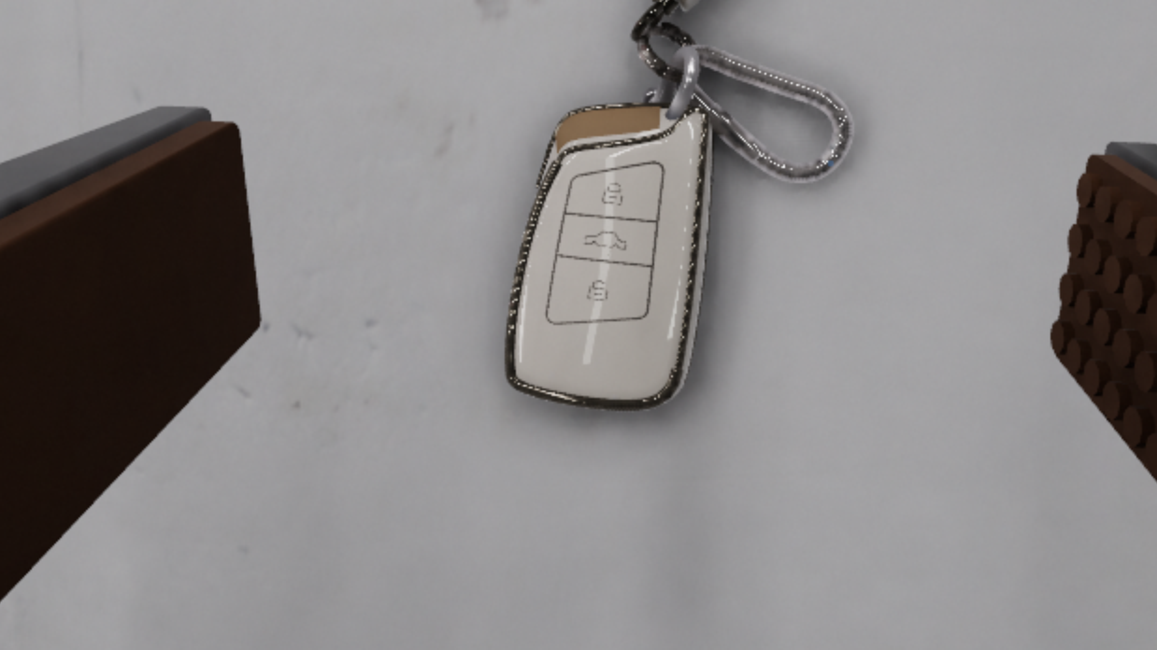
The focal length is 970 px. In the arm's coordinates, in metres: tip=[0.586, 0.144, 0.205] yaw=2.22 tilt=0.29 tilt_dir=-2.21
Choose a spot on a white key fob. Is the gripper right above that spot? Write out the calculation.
White key fob: at (645, 161)
Where the gripper would land: (707, 186)
Gap right in the image ≈ -0.014 m
Gap up in the image ≈ 0.005 m
Image right, in the arm's axes = (cos(yaw), sin(yaw)) = (cos(2.22), sin(2.22)) = (-0.605, 0.797)
Image up, in the arm's axes = (-sin(yaw), cos(yaw)) = (-0.797, -0.605)
Move = gap right * image right + gap up * image up = -0.014 * (-0.605, 0.797) + 0.005 * (-0.797, -0.605) = (0.004, -0.014) m
Goal = tip + move = (0.586, 0.144) + (0.004, -0.014) = (0.590, 0.130) m
Length of the move = sqrt(0.004^2 + (-0.014)^2) = 0.015 m
Lined up (within 0.02 m)? 0.015 < 0.02, so yes
